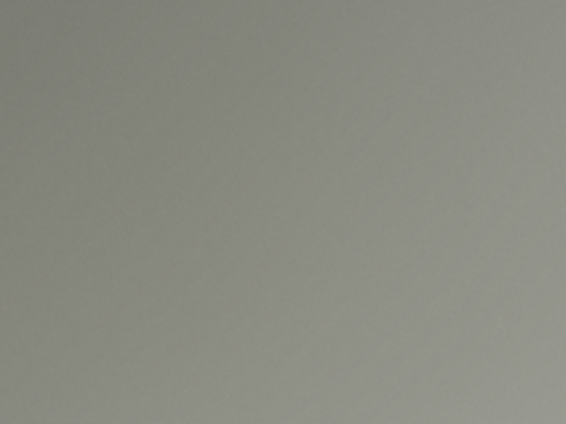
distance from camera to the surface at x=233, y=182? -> 3.23 metres
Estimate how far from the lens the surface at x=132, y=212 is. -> 3.21 metres
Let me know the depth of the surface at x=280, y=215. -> 3.27 metres
